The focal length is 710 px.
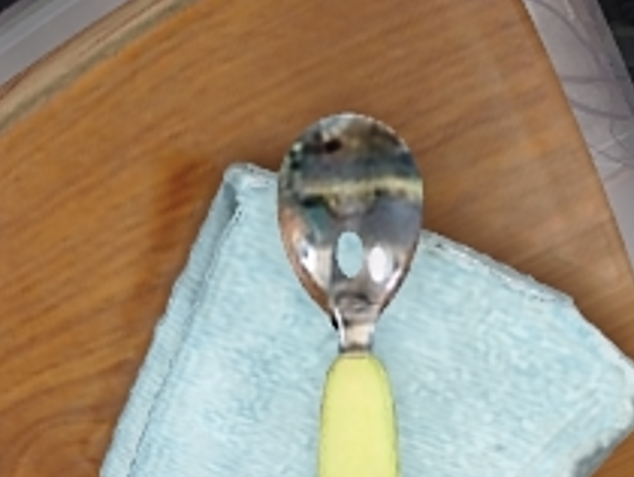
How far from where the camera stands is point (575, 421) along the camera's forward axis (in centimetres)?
16.9

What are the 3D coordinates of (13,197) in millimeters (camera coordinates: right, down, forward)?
(-80, -12, 176)

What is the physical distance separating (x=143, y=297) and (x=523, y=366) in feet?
0.32

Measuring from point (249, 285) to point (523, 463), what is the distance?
8.5 cm

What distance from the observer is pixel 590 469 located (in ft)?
0.57

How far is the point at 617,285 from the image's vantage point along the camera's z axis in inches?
6.91

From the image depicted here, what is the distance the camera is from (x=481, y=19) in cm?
16.1

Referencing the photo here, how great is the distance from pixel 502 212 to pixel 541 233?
12mm

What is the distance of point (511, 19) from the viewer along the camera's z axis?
0.16 meters

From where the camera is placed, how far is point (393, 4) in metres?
0.16

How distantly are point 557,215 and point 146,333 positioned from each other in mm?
111

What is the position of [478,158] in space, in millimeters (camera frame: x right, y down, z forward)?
(39, -20, 169)

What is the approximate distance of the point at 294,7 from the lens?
0.532 ft

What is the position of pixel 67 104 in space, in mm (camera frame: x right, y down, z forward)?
(-63, -35, 169)

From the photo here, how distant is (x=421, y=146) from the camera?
169mm

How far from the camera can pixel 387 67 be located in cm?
16.5

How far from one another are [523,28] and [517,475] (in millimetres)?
114

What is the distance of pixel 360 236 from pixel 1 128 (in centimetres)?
9.8
